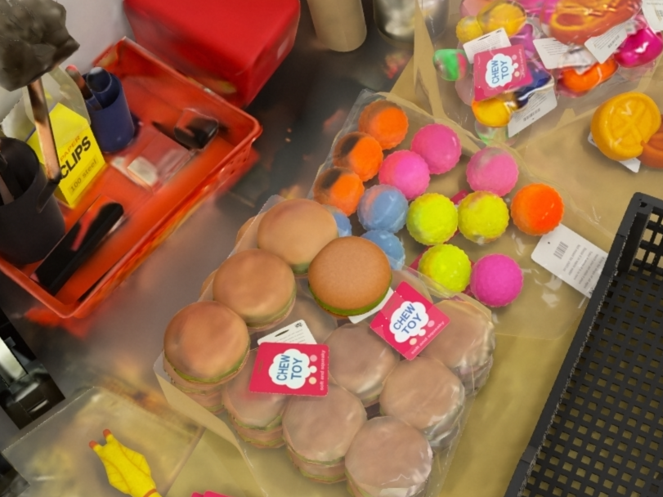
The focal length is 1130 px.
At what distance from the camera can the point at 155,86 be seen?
4.838 ft

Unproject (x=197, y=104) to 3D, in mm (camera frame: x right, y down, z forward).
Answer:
(-171, -184, 1437)

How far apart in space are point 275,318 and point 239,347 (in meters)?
0.055

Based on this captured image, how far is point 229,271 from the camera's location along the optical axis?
1189 mm

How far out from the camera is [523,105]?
4.313ft

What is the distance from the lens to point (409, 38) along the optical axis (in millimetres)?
1484

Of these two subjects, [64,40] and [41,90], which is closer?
[64,40]

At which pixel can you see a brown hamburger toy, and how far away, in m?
(364, 277), 1.176 m

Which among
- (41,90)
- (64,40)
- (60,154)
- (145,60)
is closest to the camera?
(64,40)

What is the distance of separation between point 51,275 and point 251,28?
387 mm

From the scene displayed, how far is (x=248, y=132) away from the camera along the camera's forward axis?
1399 mm

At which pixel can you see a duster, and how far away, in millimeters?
(18, 45), 1114 millimeters

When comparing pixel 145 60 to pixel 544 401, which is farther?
pixel 145 60

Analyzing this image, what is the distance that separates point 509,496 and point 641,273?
0.374 meters

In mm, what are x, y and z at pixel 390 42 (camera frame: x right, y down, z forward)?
(79, -275, 1513)

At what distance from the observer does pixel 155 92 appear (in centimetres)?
148.4

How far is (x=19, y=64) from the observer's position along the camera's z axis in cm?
112.0

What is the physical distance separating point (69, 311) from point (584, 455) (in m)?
0.592

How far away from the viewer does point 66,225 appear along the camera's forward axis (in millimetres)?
1393
